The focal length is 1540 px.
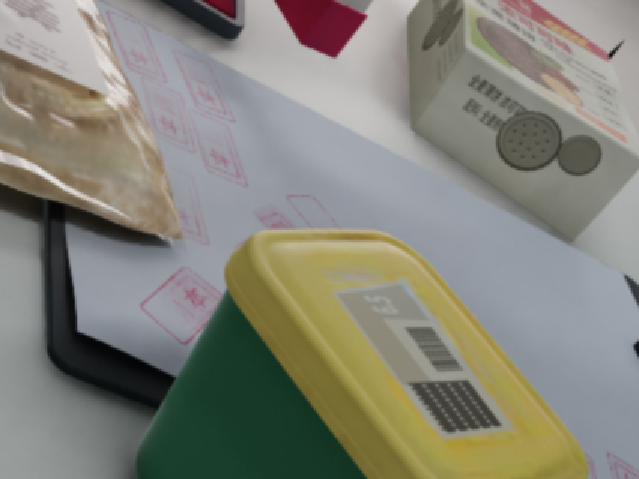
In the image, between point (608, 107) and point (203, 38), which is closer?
point (203, 38)

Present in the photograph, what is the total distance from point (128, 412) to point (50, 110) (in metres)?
0.09

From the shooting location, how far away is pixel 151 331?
432 mm

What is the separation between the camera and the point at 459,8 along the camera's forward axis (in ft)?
2.39

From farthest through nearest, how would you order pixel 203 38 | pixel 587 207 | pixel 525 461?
1. pixel 587 207
2. pixel 203 38
3. pixel 525 461

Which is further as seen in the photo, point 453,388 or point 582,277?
point 582,277

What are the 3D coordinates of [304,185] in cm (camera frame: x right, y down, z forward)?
(-0.6, -2.0, 56.9)

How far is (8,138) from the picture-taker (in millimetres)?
426

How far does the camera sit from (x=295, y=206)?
0.55 meters

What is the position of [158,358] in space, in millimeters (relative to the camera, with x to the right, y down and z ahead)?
(-44, 33, 425)

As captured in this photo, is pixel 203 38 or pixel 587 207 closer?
pixel 203 38

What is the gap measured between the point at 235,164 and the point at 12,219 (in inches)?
4.70

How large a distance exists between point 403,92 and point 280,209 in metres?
0.21

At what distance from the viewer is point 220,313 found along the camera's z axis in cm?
36.3

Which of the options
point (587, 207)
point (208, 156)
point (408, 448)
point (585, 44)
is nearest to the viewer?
point (408, 448)

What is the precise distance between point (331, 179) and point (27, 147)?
180 mm

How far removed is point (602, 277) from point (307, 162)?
0.569ft

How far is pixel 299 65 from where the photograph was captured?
67.6cm

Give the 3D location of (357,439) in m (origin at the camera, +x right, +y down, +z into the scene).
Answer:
(0.008, 0.043, 0.332)

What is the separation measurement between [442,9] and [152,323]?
1.203ft

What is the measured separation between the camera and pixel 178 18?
2.076 ft

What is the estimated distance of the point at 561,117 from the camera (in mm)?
687

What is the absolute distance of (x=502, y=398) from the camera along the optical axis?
0.37 meters
